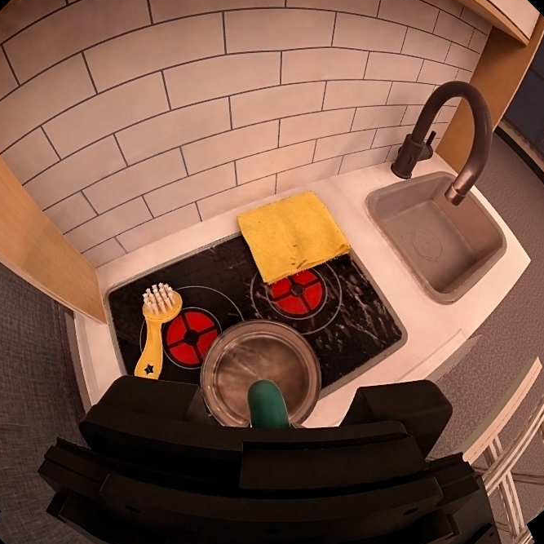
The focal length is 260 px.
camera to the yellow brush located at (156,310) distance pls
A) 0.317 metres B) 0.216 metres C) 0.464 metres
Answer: B)
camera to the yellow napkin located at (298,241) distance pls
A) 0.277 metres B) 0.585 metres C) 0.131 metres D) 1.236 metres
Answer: A)
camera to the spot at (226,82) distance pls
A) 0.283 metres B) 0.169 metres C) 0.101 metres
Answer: B)
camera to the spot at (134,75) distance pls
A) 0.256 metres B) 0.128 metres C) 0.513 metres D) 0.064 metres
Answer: B)
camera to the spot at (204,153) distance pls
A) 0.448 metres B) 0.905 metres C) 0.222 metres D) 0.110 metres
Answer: C)
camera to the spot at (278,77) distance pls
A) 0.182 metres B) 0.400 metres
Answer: A)
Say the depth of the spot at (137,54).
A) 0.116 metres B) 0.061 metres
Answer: A)
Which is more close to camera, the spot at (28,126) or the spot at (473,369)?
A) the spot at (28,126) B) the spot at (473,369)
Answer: A)
